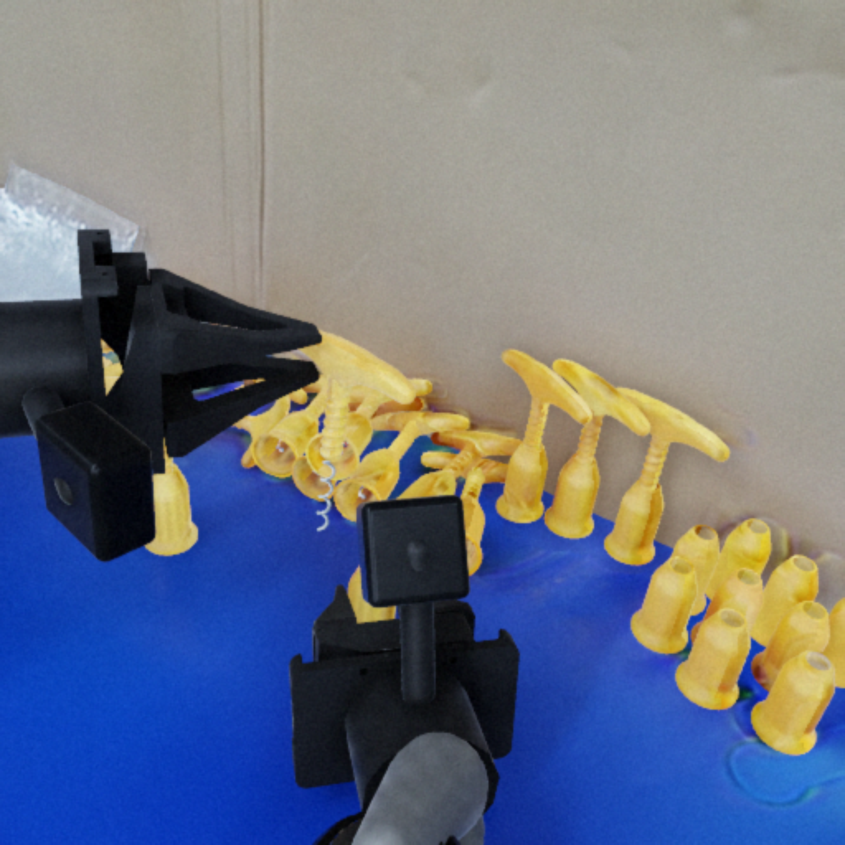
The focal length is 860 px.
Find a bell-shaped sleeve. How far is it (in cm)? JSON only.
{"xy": [715, 644], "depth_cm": 45.7}
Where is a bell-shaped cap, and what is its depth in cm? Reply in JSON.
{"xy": [789, 720], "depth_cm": 44.7}
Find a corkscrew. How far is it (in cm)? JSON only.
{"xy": [525, 367], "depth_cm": 54.4}
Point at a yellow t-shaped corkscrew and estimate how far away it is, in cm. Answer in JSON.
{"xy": [339, 372], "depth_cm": 39.8}
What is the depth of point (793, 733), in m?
0.450
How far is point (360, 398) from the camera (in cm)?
64.2
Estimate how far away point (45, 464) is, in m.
0.303
